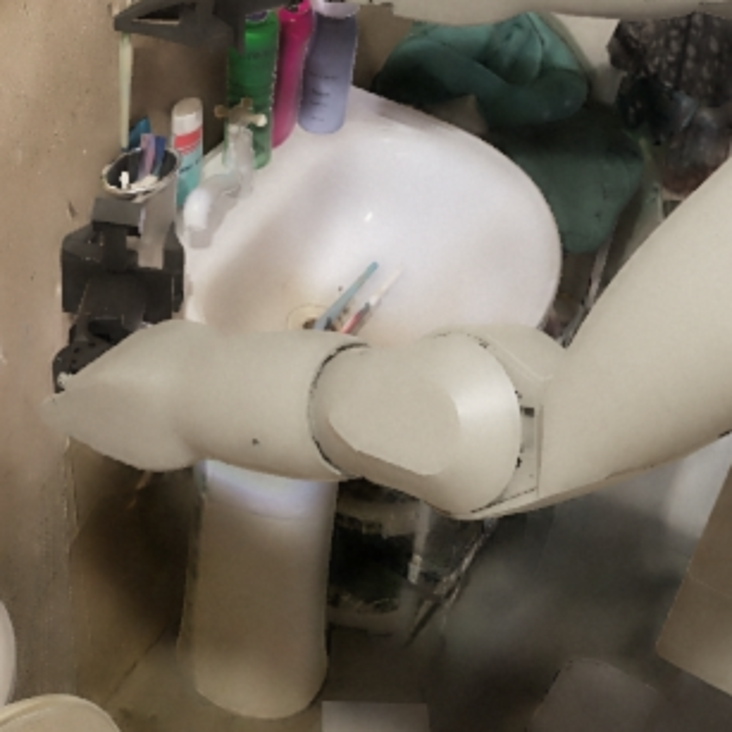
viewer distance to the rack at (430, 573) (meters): 2.10
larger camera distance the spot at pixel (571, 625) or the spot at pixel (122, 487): spot at pixel (571, 625)
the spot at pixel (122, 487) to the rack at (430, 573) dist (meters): 0.55
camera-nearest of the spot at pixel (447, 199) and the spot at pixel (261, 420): spot at pixel (261, 420)
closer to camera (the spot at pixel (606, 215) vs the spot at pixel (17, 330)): spot at pixel (17, 330)
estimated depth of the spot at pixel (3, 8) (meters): 1.10
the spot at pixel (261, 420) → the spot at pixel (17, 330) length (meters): 0.46
